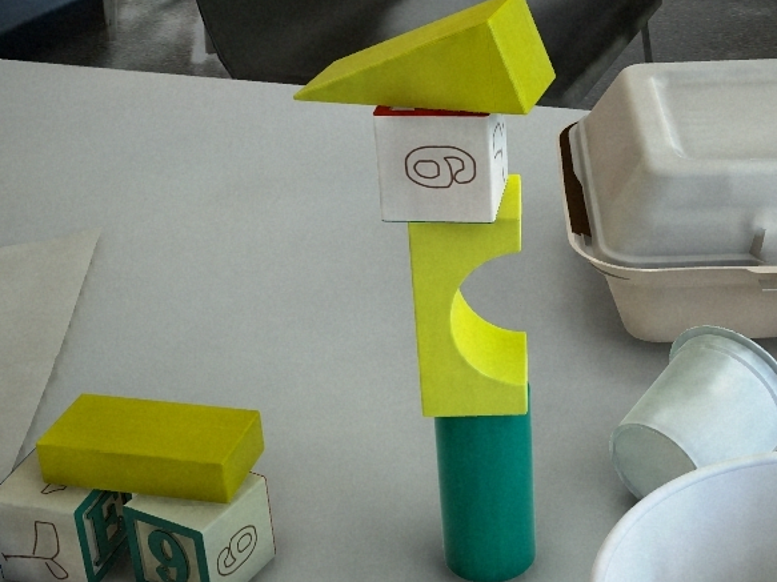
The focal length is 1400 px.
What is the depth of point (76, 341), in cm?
55.8
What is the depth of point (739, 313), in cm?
52.1
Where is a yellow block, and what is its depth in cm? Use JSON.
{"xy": [465, 64], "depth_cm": 34.4}
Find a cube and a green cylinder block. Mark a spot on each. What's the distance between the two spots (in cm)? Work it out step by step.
Cube: pixel (163, 565), depth ≈ 41.2 cm
Green cylinder block: pixel (497, 492), depth ≈ 40.2 cm
Gap in the image plane ≈ 10.1 cm
Depth gap = 41.2 - 40.2 = 1.0 cm
Total distance = √(gap in the image plane² + depth gap²) = √(10.1² + 1.0²) = 10.1 cm
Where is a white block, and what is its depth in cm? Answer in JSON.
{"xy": [451, 185], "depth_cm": 35.7}
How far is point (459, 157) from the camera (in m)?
0.35
